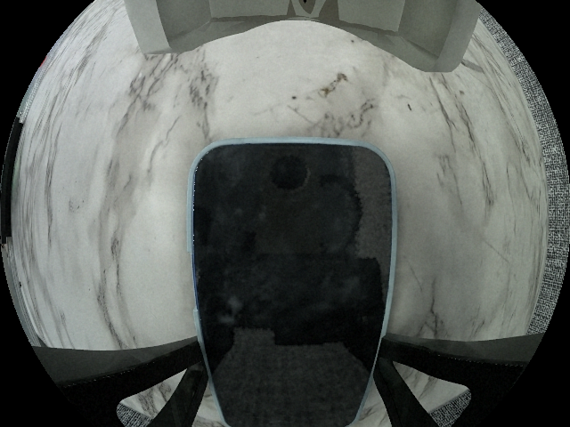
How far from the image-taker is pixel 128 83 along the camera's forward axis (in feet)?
0.24

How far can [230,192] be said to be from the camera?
6.3 centimetres

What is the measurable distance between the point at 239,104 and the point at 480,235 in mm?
143

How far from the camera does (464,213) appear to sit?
7.3 cm

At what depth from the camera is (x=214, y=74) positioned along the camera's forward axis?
0.07 meters

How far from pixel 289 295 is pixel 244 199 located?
35 millimetres

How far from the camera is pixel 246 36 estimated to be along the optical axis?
0.242ft

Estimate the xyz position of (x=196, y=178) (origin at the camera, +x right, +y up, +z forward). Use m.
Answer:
(-0.031, 0.012, 0.063)

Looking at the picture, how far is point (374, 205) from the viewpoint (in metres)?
0.06

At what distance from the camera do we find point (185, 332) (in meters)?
0.07

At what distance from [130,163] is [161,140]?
2.1 centimetres

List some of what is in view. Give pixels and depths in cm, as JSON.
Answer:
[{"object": "black phone", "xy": [294, 365], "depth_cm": 6.1}, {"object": "light blue phone case", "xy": [393, 267], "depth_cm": 6.2}]

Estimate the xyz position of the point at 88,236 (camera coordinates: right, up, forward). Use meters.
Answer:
(-0.115, -0.013, 0.074)

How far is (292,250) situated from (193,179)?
4.1 centimetres

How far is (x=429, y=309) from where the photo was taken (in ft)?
0.24
